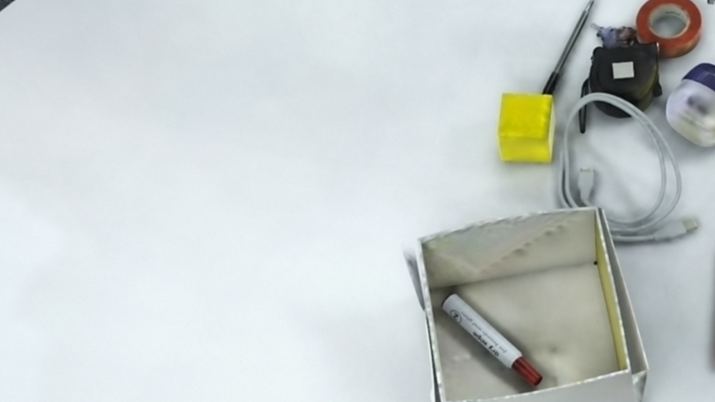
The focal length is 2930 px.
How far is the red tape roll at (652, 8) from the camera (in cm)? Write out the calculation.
Physical span ≈ 6.5 cm
Opposite edges: (636, 26), (701, 26)
Span in pixels = 701 − 636 = 65 px
Depth = focal length × physical span / span in pixels = 2930 × 6.5 / 65 = 293.0 cm
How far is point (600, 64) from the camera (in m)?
2.909
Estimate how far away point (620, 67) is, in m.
2.900
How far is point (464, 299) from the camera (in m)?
2.837
